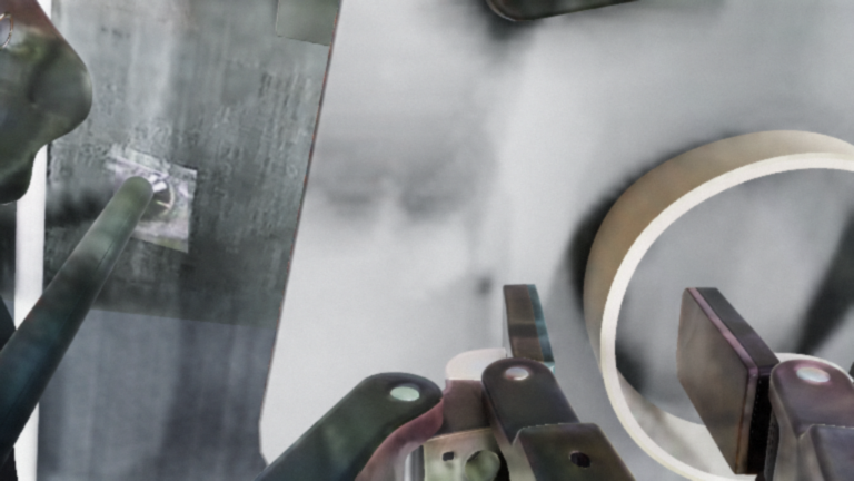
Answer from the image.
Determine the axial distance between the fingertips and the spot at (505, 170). 18 millimeters
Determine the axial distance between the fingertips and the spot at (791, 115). 32 millimeters
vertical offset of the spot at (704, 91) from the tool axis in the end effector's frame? up by 47 millimeters
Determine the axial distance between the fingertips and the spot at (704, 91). 28 millimeters
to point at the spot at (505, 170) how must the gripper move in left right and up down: left by 22 millimeters / up by 30 millimeters
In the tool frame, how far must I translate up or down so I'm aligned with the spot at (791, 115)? up by 41 millimeters
